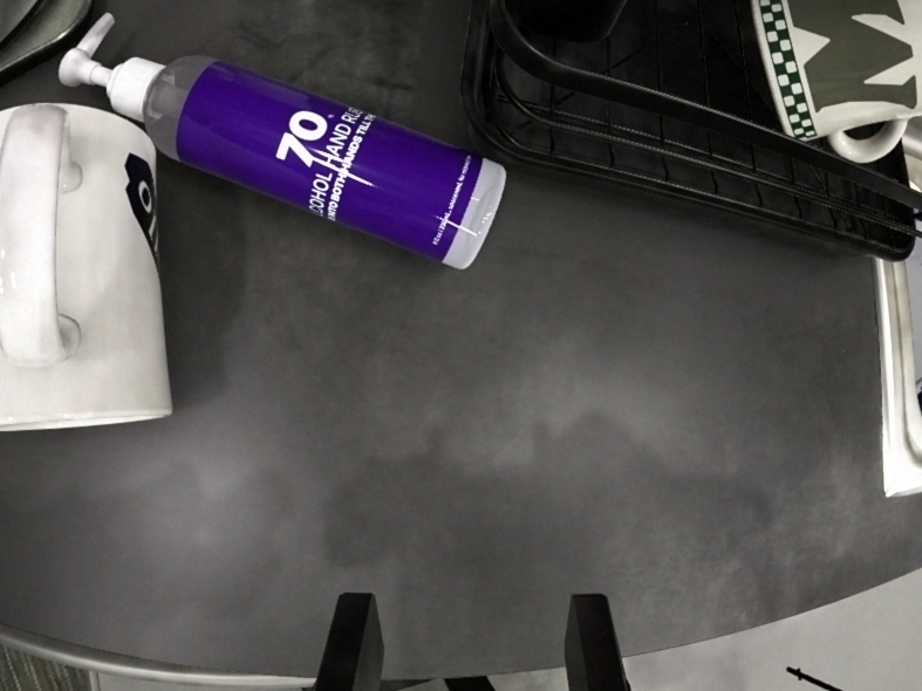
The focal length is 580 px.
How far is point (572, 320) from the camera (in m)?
0.269
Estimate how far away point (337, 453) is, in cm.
23.0
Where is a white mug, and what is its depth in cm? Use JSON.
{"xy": [16, 330], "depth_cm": 10.8}
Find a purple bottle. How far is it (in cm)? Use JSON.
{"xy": [452, 223], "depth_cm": 21.9}
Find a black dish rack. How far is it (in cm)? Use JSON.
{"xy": [503, 27], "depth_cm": 15.0}
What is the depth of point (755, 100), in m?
0.315
